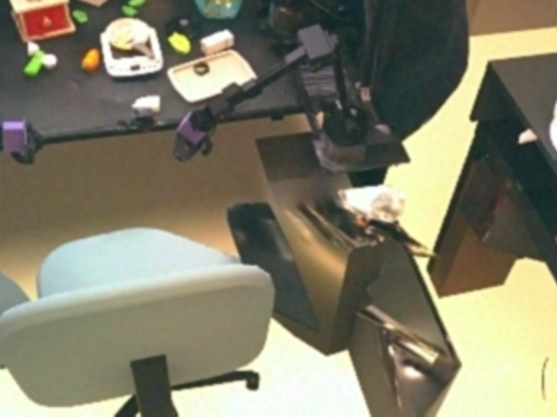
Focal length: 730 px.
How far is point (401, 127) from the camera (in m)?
1.962
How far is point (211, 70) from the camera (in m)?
2.060
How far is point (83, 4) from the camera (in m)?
2.210
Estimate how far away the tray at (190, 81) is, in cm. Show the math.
Actual span ≈ 22.4 cm
Edges: (174, 88), (246, 64)
Span in pixels = √((246 - 174)² + (88 - 64)²) = 76 px
Depth = focal length × actual span / span in pixels = 730 × 22.4 / 76 = 215.2 cm
